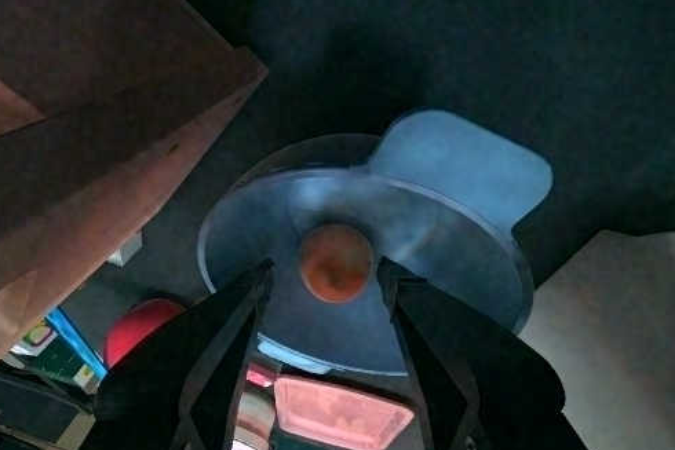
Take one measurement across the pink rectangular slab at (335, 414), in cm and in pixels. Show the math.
Actual size ≈ 14.7 cm
Edges: (275, 399), (400, 431)
Apparent size = √((400 - 275)² + (431 - 399)²) = 129 px
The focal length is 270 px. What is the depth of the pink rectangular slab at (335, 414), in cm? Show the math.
Depth = focal length · actual size / apparent size = 270 · 14.7 / 129 = 30.8 cm
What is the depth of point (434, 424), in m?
0.09
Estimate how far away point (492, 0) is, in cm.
8.6
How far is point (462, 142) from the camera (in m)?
0.06
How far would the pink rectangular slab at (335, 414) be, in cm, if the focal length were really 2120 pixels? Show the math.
Depth = focal length · actual size / apparent size = 2120 · 14.7 / 129 = 241.6 cm
